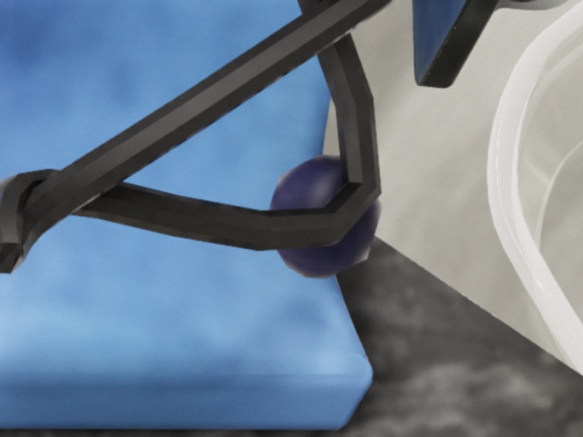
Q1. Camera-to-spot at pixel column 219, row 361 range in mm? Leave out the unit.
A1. 508

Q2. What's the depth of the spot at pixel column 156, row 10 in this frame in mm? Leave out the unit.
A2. 536

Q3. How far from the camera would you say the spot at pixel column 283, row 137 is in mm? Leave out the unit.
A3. 530

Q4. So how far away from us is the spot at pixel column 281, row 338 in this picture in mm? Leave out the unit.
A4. 512

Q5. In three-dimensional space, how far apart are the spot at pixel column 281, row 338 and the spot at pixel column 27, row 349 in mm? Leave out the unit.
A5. 45

